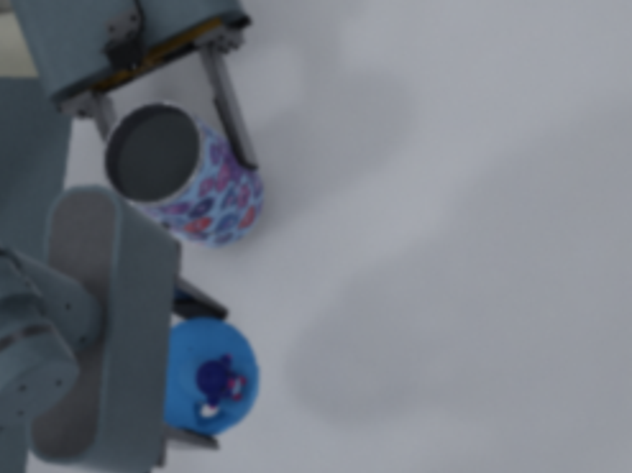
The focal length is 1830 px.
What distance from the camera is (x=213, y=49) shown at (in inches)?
50.23

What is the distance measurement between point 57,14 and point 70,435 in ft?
1.28

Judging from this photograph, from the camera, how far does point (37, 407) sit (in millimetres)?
889

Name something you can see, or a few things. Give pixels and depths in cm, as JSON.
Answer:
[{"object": "blue printed tumbler", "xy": [165, 134], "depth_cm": 126.6}]

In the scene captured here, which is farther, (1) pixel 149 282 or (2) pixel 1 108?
(2) pixel 1 108

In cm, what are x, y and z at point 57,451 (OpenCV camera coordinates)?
(-14.3, 11.9, 101.3)

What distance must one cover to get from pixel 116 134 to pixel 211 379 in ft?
0.64

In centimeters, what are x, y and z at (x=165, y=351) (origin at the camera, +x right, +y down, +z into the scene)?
(-9.0, 6.8, 109.0)

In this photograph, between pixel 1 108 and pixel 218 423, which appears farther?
pixel 1 108

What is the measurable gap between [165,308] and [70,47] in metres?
0.28

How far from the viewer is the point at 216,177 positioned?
122.1cm

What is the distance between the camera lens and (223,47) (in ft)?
4.22

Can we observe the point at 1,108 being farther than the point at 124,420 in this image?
Yes

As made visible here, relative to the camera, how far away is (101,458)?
1.02 metres

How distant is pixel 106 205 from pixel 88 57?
0.880ft

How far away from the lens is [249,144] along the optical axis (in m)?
1.27

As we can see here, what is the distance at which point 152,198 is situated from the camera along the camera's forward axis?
4.199ft

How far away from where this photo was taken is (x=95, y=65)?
128.1 cm
